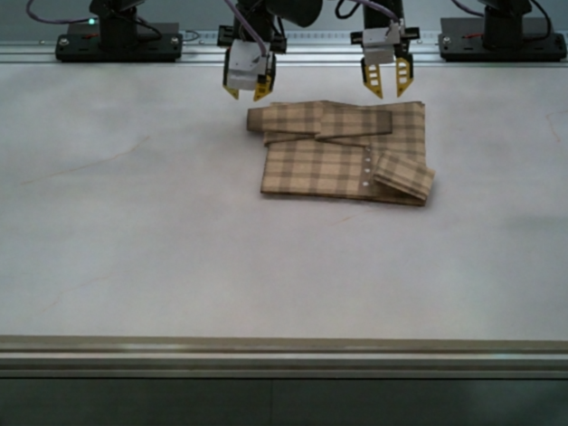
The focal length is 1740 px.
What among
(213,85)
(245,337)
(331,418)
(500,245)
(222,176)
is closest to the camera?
(245,337)

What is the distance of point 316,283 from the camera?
87.33 inches

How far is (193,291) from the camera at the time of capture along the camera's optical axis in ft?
7.235

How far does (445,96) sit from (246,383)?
870 mm

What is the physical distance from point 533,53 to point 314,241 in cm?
62.2

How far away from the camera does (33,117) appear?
2594mm

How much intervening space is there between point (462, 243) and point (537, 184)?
18.8 centimetres

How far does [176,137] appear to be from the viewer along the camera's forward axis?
2538mm

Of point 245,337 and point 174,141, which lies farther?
point 174,141

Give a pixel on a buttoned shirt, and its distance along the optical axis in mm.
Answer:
(341,151), 2487 mm

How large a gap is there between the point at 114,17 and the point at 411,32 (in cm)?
50.0

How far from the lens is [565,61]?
2.744 m

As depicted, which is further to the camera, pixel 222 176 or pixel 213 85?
pixel 213 85

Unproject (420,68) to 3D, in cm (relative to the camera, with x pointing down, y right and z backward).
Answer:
(-22.6, 21.2, -271.6)

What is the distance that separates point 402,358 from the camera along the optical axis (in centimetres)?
210.3

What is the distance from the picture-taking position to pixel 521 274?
7.321ft

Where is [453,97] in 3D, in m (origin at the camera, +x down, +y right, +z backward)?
(-0.175, 0.256, -2.635)

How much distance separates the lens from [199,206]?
237.7 centimetres
